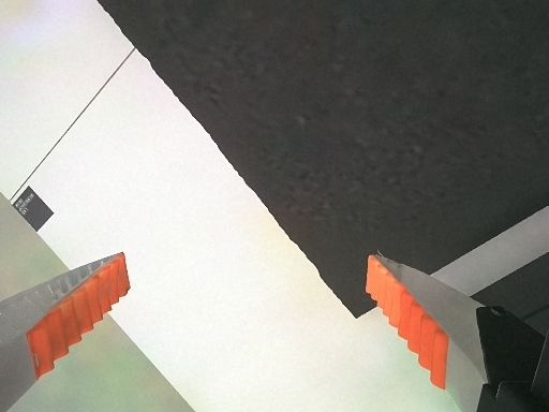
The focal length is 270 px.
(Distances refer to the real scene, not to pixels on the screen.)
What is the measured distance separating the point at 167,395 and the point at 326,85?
5.156 ft

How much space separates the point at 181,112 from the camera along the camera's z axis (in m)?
0.277

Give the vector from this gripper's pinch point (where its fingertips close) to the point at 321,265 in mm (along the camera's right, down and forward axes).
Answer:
(57, 35, 169)

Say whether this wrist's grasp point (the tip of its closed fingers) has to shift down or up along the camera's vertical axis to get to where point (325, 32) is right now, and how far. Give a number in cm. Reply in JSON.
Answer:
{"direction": "up", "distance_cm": 17.3}

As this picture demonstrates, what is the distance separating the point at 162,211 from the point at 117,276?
0.220 m

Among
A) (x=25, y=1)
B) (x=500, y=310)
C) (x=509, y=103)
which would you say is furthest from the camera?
(x=25, y=1)

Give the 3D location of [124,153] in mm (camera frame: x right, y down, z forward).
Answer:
(-165, -57, 297)

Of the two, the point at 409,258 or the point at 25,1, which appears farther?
the point at 25,1

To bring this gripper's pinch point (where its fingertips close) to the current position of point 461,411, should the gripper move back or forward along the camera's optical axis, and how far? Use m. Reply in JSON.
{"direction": "back", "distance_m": 0.047}

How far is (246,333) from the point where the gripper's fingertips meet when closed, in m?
0.249

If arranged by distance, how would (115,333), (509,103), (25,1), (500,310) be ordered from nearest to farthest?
(500,310) → (509,103) → (25,1) → (115,333)

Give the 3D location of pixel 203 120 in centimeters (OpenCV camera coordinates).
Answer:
(-7.0, -8.3, 26.3)

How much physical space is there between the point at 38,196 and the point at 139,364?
4.197 feet

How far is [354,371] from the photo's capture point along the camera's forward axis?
304mm

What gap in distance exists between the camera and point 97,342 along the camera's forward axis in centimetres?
130.5

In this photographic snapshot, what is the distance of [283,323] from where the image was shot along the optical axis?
0.307 m

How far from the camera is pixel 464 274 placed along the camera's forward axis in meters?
0.263

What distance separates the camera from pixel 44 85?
297mm

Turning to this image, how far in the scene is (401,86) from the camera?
229mm

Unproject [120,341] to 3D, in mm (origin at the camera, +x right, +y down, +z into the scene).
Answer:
(-730, 644, 1279)

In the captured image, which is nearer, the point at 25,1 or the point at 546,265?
the point at 546,265

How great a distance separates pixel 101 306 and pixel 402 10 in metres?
0.282

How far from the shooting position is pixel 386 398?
305mm

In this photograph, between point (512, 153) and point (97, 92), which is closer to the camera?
point (512, 153)

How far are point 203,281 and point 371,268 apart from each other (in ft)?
0.832

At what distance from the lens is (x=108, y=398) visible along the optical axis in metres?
1.366

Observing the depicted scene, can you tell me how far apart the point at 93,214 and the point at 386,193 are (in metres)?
0.326
